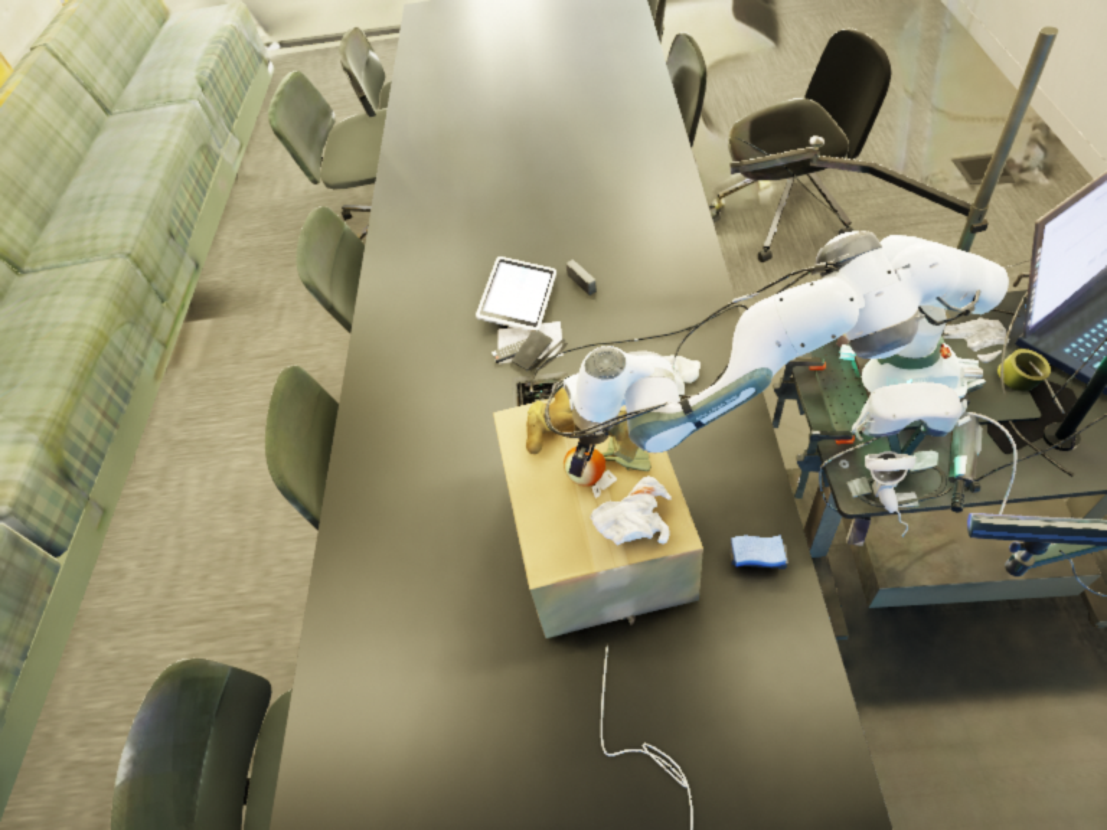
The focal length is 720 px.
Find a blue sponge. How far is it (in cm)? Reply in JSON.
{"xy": [773, 555], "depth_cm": 162.7}
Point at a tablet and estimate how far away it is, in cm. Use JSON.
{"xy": [510, 287], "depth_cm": 225.4}
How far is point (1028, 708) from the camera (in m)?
2.075
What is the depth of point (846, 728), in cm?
144.6
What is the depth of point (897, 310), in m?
1.157
